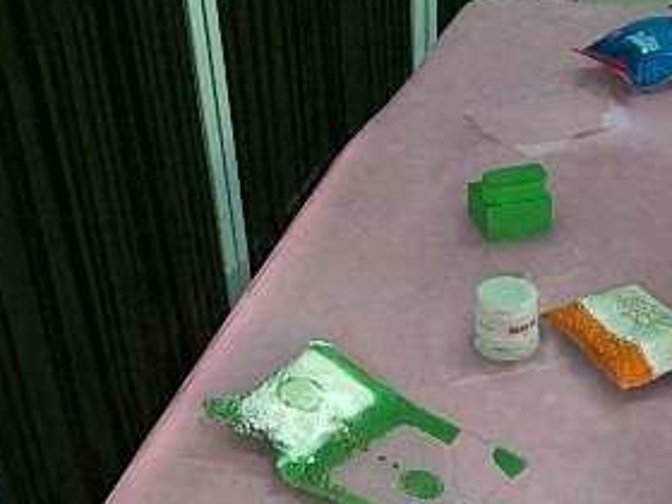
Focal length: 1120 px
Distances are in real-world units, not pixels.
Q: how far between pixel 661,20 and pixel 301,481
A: I'd say 0.817 m.
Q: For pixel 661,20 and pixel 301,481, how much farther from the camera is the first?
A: 0.544 m more distance.
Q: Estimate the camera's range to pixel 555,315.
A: About 0.915 m from the camera.
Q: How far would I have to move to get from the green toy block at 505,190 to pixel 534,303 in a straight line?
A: Roughly 0.177 m in a straight line.
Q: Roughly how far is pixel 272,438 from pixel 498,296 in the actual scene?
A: approx 0.218 m
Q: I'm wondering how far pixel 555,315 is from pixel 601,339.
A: Around 0.054 m.
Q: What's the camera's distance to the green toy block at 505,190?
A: Approximately 1.031 m.
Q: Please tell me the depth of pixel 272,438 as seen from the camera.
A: Roughly 0.813 m.
